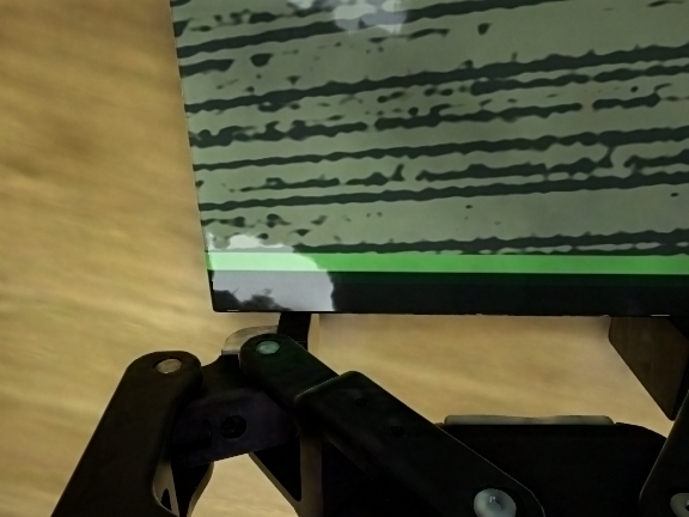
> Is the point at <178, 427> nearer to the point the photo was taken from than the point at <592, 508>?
no
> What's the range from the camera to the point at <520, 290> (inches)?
The depth is 4.9 inches.
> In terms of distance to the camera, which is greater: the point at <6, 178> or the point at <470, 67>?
That's the point at <6, 178>.
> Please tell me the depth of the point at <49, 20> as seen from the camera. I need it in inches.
Its depth is about 5.3 inches.
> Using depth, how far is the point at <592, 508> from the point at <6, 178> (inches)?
Approximately 6.1 inches.
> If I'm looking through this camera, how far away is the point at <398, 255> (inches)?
Close to 4.8 inches.
